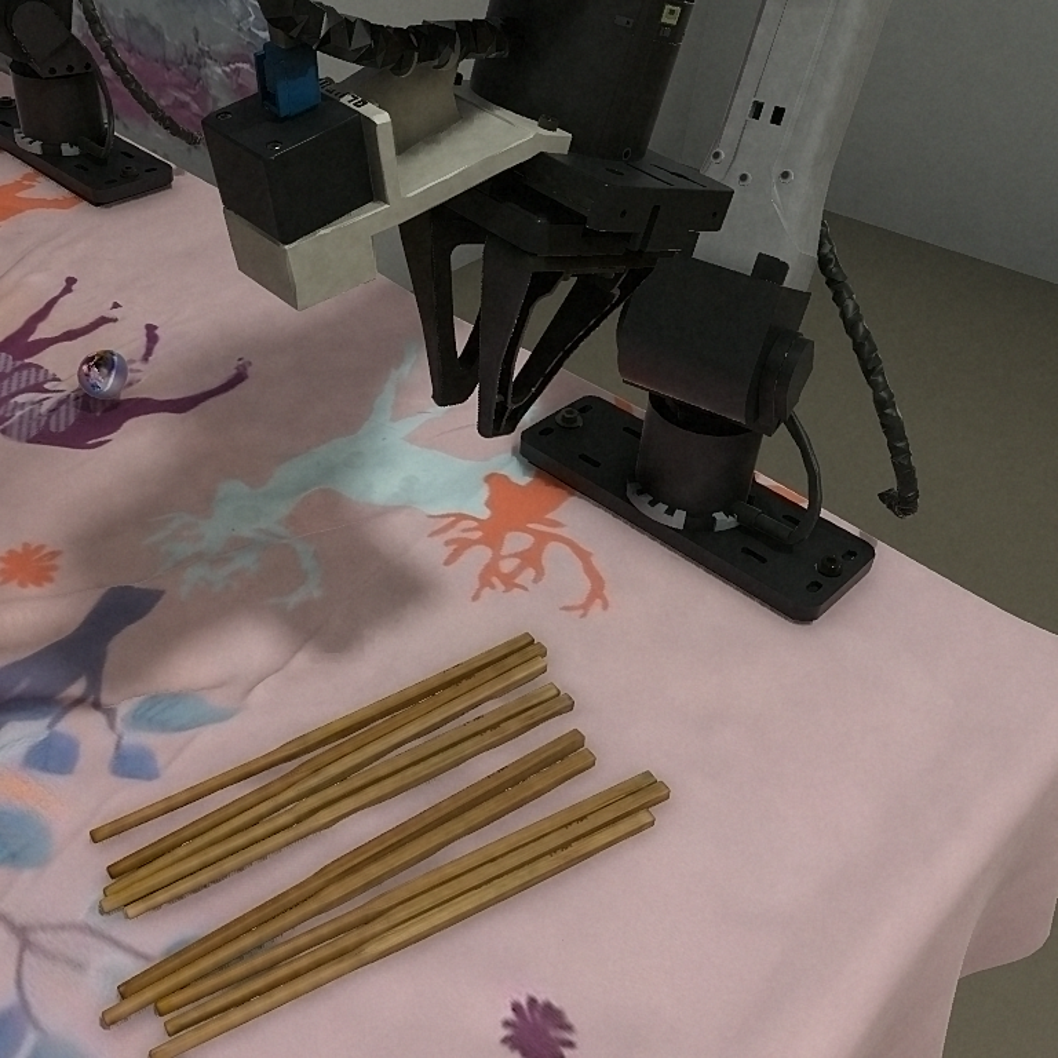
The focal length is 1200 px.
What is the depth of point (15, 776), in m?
0.492
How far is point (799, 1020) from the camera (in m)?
0.431
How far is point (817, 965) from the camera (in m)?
0.450
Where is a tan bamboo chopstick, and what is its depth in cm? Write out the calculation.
Position in the image: (522, 641)
Opposite edges: (92, 840), (534, 639)
Span in pixels = sqrt((534 - 92)**2 + (840 - 639)**2) = 486 px
Actual span ~ 21.0 cm
Depth = focal length * actual span / span in pixels = 1200 * 21.0 / 486 = 51.9 cm
